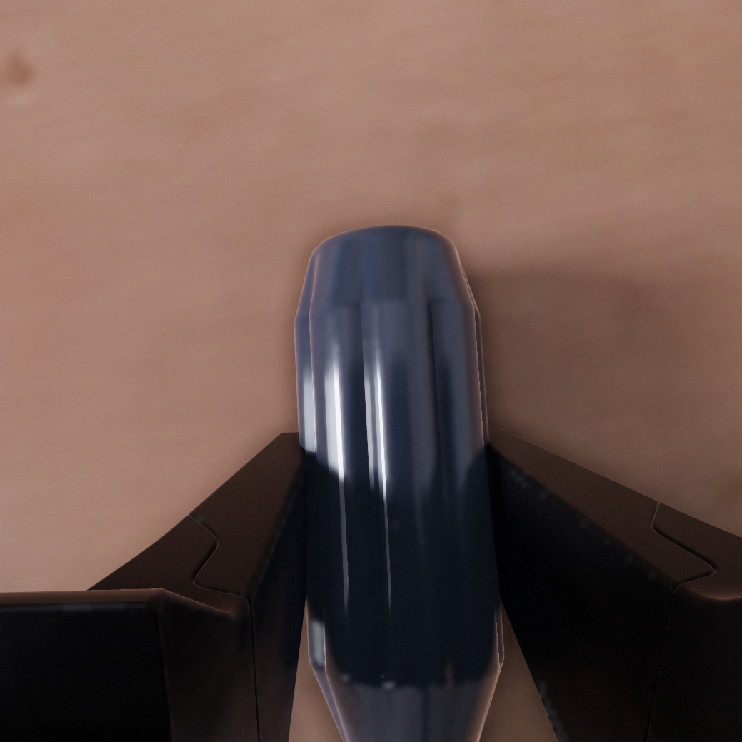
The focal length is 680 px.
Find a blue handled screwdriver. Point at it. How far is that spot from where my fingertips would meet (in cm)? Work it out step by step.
Where the fingertips would meet: at (378, 461), depth ≈ 10.9 cm
Blue handled screwdriver: at (373, 435), depth ≈ 8.9 cm
Ahead = object depth - fingertip depth = 8.9 - 10.9 = -2.0 cm
Right of the fingertips ≈ -0.3 cm
Down from the fingertips ≈ -0.7 cm
Distance = √(ahead² + right² + down²) = √((-2.0)² + (-0.3)² + (-0.7)²) = 2.1 cm
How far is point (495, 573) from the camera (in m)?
0.09
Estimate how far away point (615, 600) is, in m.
0.07
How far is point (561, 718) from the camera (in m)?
0.08
